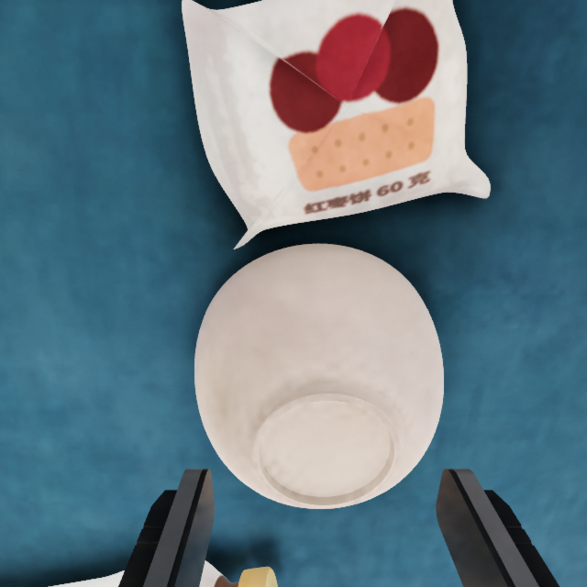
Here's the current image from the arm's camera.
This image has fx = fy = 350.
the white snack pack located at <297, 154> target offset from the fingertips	Left by 0.3 inches, up by 3.8 inches, forward by 2.0 inches
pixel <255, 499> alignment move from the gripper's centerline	Left by 1.3 inches, down by 4.0 inches
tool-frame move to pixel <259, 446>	Left by 0.9 inches, up by 0.1 inches, forward by 0.6 inches
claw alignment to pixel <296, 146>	Left by 0.3 inches, up by 3.9 inches
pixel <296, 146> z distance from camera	4.8 inches
